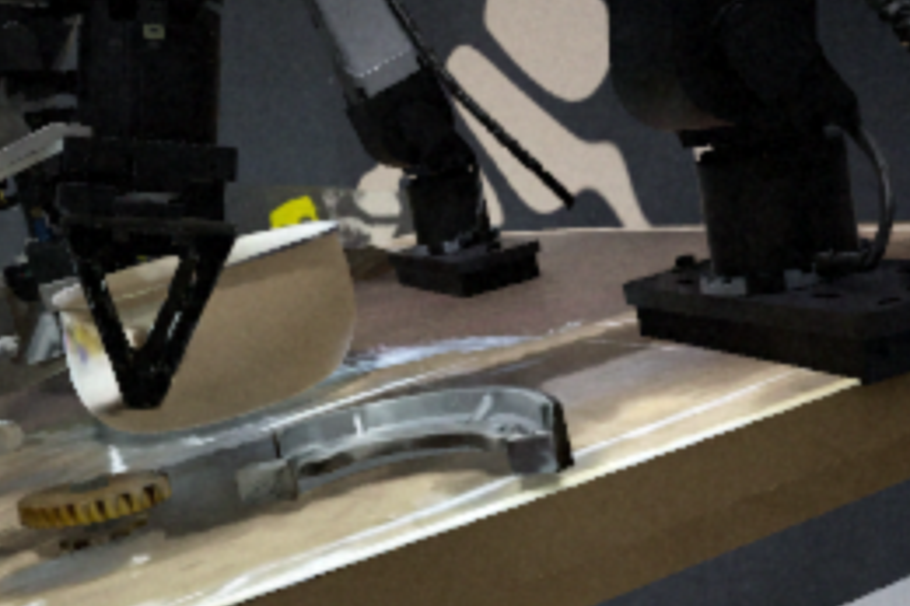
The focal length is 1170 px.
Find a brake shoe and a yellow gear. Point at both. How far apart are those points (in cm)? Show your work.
Brake shoe: pixel (411, 425), depth ≈ 47.7 cm
Yellow gear: pixel (85, 513), depth ≈ 46.6 cm
Gap across the image ≈ 13.6 cm
Depth gap = 47.7 - 46.6 = 1.1 cm
Straight-line distance = √(gap across the image² + depth gap²) = √(13.6² + 1.1²) = 13.6 cm
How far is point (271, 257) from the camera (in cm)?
62.9
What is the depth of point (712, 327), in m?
0.541
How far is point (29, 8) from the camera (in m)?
0.475
